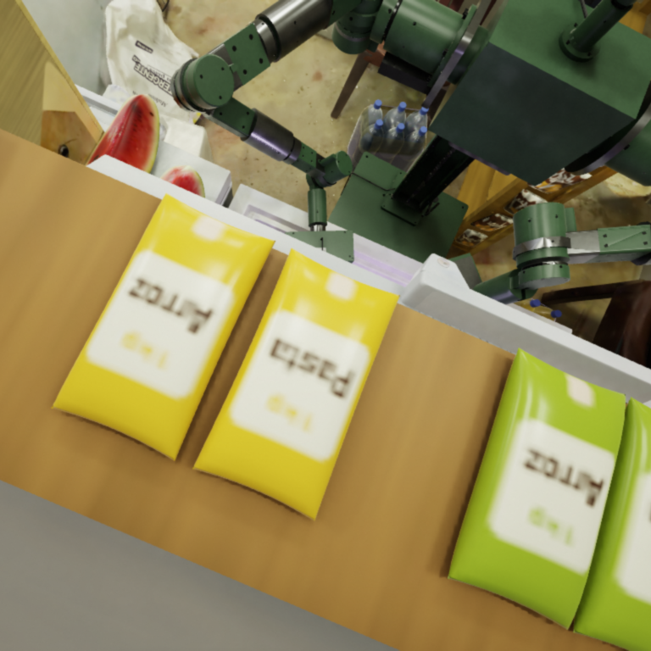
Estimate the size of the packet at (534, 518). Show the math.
Actual size ≈ 18.4 cm
Edges: (509, 599), (578, 378)
Apparent size = √((578 − 509)² + (599 − 378)²) = 232 px
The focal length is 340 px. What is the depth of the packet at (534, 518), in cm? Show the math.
Depth = focal length × actual size ÷ apparent size = 340 × 18.4 ÷ 232 = 27.0 cm
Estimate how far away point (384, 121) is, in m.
1.500
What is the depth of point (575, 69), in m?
0.553
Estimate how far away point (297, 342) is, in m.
0.267
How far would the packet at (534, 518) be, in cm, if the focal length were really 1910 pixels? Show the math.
Depth = focal length × actual size ÷ apparent size = 1910 × 18.4 ÷ 232 = 151.5 cm
